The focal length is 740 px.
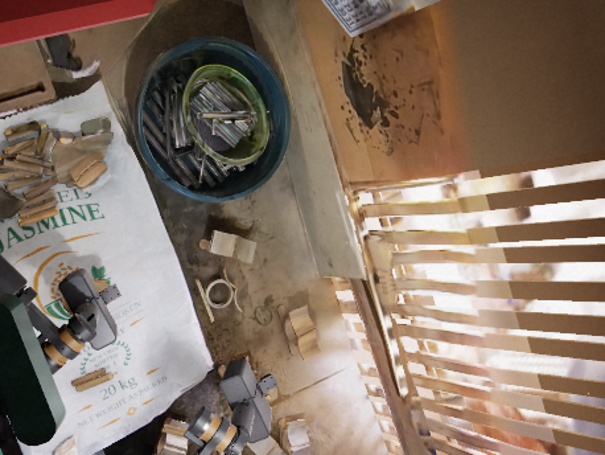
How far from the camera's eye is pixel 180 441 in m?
1.57

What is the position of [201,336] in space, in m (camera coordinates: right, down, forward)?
(-0.226, 0.244, 1.660)

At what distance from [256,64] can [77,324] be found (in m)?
0.77

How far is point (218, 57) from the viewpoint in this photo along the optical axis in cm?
170.6

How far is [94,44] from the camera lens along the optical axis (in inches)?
62.53

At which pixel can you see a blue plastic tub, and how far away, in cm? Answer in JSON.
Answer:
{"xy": [278, 139], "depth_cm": 173.5}

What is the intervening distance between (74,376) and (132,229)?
327mm

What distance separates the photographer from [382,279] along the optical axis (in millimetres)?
1717

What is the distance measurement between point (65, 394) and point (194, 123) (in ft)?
2.07

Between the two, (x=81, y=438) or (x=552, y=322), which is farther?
(x=81, y=438)

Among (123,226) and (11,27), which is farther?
(123,226)

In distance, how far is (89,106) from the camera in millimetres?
1547

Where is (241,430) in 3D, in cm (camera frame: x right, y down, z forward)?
(-10.9, 36.1, 131.7)

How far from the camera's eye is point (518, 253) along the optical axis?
1400 millimetres

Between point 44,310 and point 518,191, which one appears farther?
point 44,310

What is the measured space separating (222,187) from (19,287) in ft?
2.09

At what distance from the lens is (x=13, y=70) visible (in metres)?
1.45

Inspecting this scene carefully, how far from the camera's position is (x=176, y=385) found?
1.63 m
